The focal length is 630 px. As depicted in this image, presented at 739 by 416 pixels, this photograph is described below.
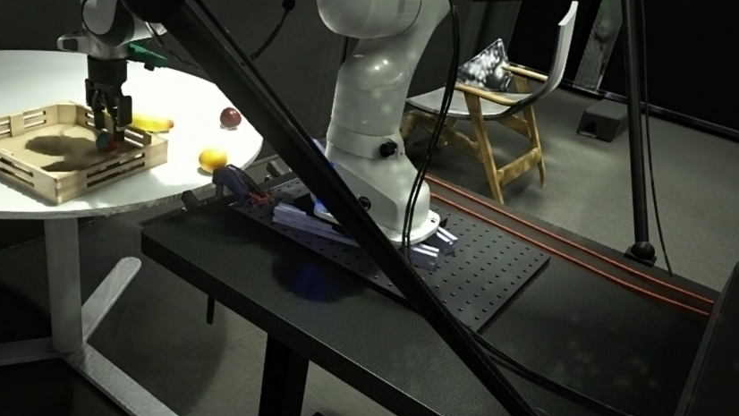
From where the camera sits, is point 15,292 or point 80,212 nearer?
point 80,212

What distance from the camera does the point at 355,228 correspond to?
51.6cm

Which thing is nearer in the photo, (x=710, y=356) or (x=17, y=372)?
(x=710, y=356)

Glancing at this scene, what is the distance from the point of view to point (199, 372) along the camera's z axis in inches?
72.42

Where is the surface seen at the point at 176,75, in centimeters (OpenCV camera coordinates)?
(-58.1, -39.9, 187.2)

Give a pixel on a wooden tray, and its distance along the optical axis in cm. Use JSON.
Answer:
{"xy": [69, 145], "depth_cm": 131.8}

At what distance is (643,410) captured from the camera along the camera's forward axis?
786mm

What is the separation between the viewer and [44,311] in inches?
76.45

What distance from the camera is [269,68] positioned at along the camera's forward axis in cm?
301.2

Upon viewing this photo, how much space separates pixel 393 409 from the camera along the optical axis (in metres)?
0.755

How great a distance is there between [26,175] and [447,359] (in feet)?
2.719

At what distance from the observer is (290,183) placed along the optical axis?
1157 mm

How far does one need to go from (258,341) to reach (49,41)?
118.9 centimetres

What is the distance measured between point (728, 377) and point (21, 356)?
1720 millimetres

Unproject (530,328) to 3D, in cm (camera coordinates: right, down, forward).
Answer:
(22.6, 17.0, 89.8)

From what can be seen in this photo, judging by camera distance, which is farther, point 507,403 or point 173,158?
point 173,158

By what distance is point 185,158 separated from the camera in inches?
54.14

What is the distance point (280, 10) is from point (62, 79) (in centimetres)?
142.7
